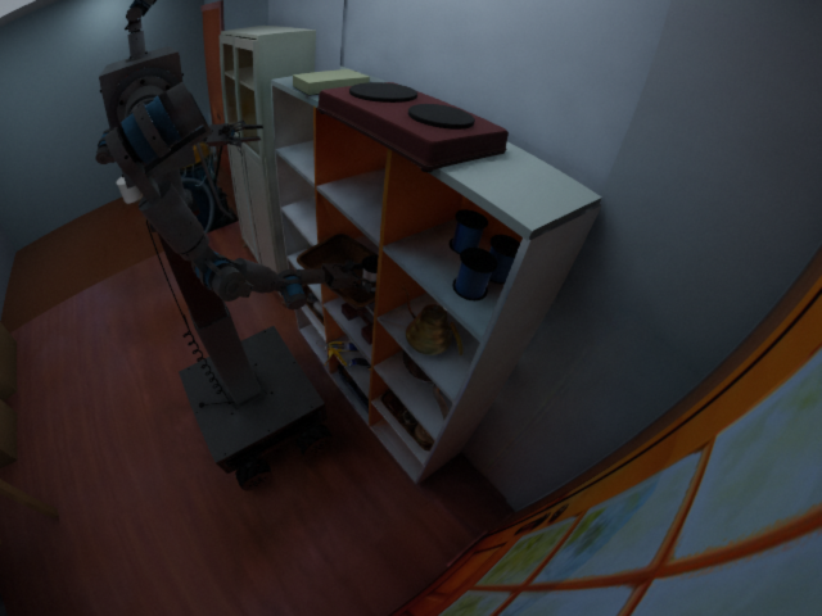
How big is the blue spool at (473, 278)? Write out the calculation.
Physical size ≈ 12.9 cm
Opposite edges: (468, 300), (481, 249)
Size in the image = √((481 − 468)² + (300 − 249)²) = 53 px
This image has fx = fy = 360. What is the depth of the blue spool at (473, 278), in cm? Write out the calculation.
Depth = focal length × physical size / size in the image = 360 × 12.9 / 53 = 87.6 cm
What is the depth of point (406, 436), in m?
1.55
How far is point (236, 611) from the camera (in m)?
1.12
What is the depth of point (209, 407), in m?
1.49
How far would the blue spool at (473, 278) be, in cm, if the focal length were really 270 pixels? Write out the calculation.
Depth = focal length × physical size / size in the image = 270 × 12.9 / 53 = 65.7 cm
